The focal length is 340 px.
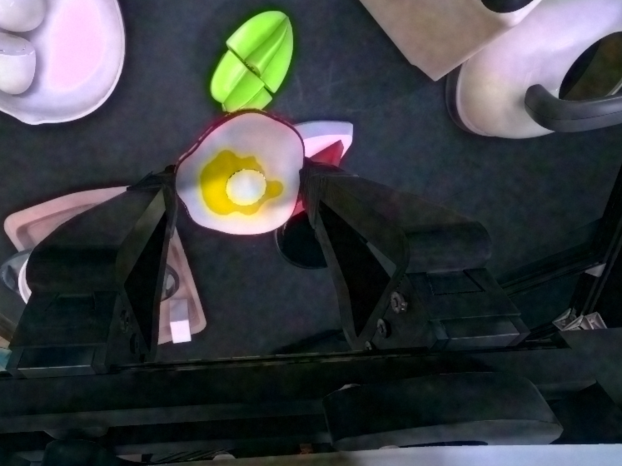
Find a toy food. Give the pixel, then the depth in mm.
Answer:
(261,180), 136 mm

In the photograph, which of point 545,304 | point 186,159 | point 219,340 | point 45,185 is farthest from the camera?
point 545,304

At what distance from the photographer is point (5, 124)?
0.697ft

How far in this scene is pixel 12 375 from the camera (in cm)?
5.4

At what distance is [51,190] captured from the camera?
0.252 m

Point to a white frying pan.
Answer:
(73, 67)

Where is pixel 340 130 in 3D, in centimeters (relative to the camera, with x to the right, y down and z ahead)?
(1.7, -8.9, 30.8)

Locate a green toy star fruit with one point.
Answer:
(265,35)

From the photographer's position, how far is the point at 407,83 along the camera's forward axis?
0.327 metres

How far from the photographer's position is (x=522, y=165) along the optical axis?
0.438 meters

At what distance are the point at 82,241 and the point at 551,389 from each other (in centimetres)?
10.1

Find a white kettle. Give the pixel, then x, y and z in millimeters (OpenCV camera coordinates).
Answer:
[612, 26], at (188, -137, 284)

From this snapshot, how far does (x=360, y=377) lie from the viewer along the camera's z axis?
0.221 feet

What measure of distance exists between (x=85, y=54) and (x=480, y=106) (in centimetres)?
31.6

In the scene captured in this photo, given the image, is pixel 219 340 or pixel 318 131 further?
pixel 219 340

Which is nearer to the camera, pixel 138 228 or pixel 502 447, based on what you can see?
pixel 502 447

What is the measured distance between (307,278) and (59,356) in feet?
1.240

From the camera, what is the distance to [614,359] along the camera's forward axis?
3.22 inches

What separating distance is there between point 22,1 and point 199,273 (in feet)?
0.906

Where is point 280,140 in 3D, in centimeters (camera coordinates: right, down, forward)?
(-1.5, -3.6, 13.0)

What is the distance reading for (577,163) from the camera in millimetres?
466
